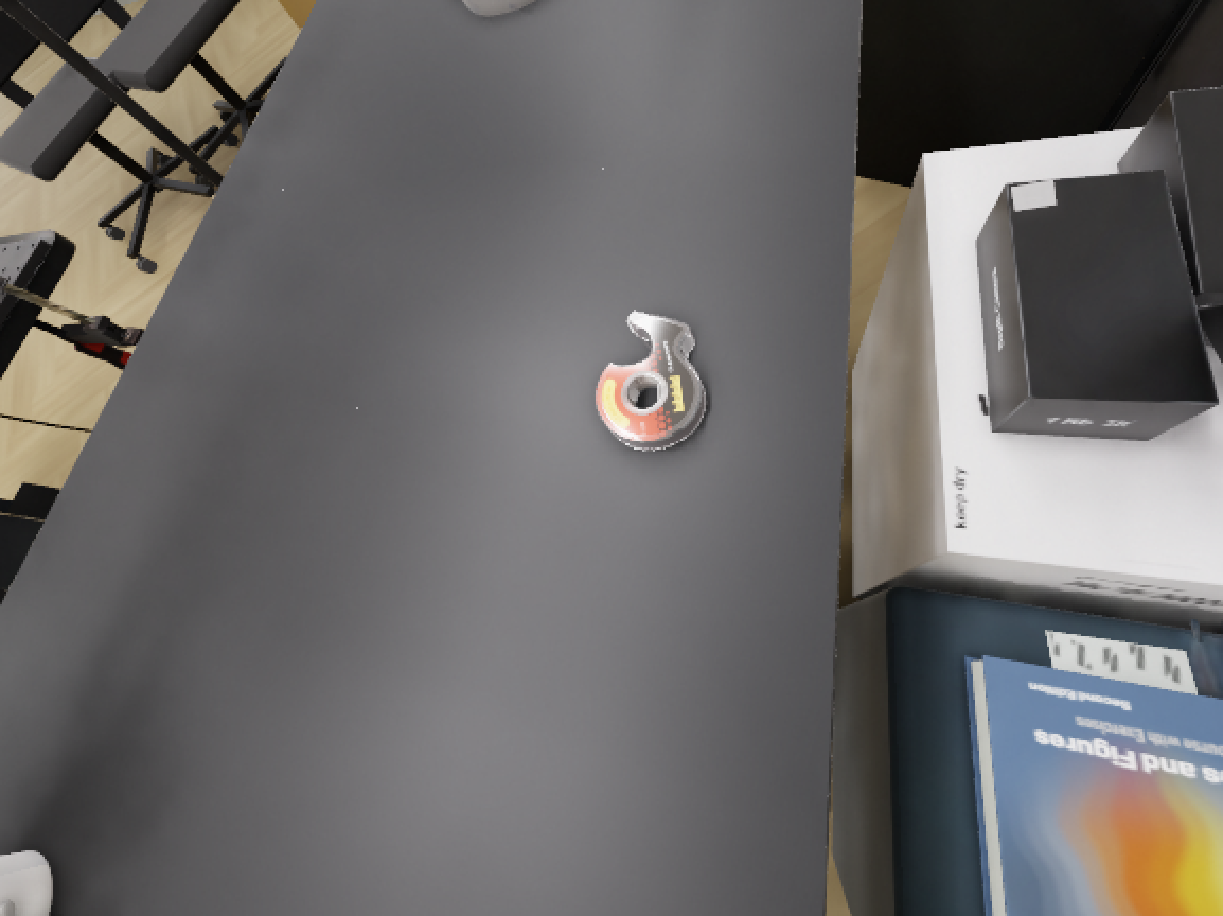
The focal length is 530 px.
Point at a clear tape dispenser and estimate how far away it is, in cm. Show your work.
Location: (666, 427)
Edge pixels: (629, 446), (684, 324)
Span in pixels = sqrt((684 - 629)**2 + (446 - 324)**2) = 134 px
True span ~ 8.8 cm
Distance from the camera = focal length * true span / span in pixels = 530 * 8.8 / 134 = 34.8 cm
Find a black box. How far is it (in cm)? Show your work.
Location: (1094, 291)
Edge pixels: (1084, 176), (1106, 438)
Span in pixels = sqrt((1106 - 1084)**2 + (438 - 176)**2) = 263 px
True span ~ 21.3 cm
Distance from the camera = focal length * true span / span in pixels = 530 * 21.3 / 263 = 42.9 cm
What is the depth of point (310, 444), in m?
0.443
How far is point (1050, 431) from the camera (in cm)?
43.3
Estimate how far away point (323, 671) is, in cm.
36.0
